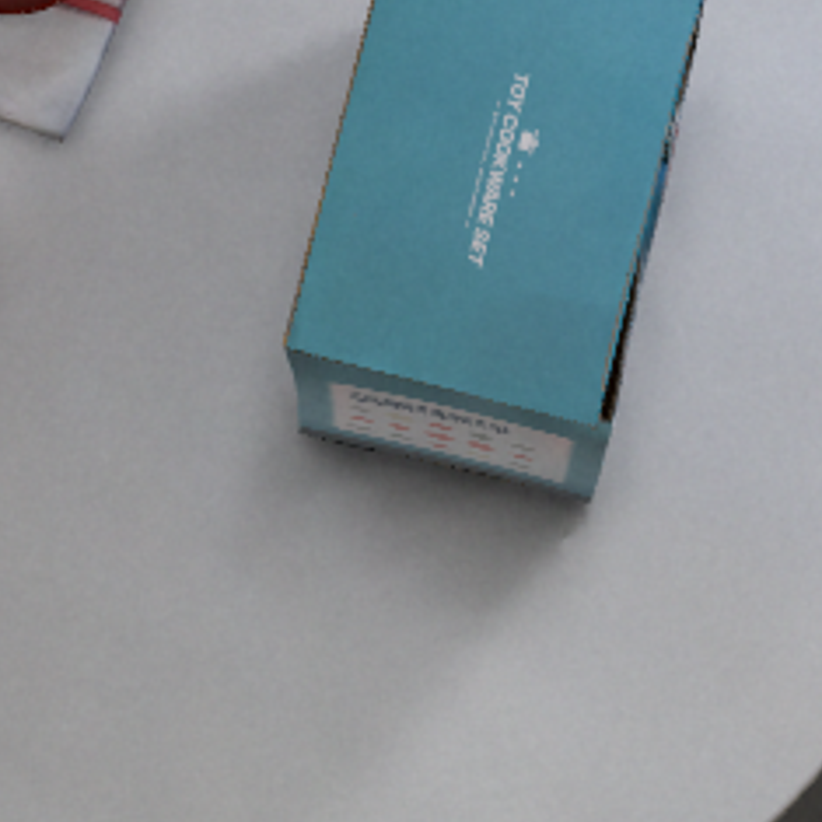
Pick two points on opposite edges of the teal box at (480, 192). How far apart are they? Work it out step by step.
True size: about 15.4 cm
Edge pixels: (332, 157), (653, 233)
Apparent size = sqrt((653 - 332)^2 + (233 - 157)^2) = 330 px
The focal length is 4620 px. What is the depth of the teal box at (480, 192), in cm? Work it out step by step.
Depth = focal length * true size / apparent size = 4620 * 15.4 / 330 = 215.6 cm
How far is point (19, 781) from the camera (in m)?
2.237
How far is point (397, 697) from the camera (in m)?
2.260
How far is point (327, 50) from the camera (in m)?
2.335
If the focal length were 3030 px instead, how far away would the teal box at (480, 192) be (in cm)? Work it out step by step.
Depth = focal length * true size / apparent size = 3030 * 15.4 / 330 = 141.4 cm
